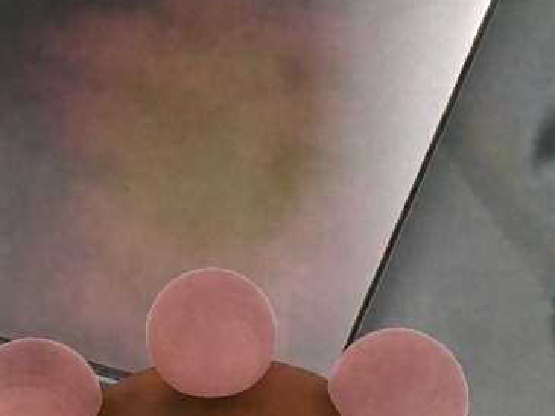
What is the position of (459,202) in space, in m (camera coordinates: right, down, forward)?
(0.031, -0.001, 0.239)

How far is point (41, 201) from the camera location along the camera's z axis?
217 millimetres

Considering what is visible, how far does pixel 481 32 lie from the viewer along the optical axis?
21.1cm

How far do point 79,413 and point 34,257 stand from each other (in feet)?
0.238

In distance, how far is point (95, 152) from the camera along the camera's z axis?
0.702 feet

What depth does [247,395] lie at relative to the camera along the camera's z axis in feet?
0.496

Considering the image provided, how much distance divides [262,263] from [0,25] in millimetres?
57

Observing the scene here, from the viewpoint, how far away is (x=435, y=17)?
0.209m

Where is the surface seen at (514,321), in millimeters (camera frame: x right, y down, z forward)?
(43, 20, 248)

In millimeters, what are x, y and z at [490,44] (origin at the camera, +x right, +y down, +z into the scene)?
(35, -27, 228)

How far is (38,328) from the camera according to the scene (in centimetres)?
22.5

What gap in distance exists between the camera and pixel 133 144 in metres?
0.214

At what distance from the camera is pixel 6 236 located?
219mm

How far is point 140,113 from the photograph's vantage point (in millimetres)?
212
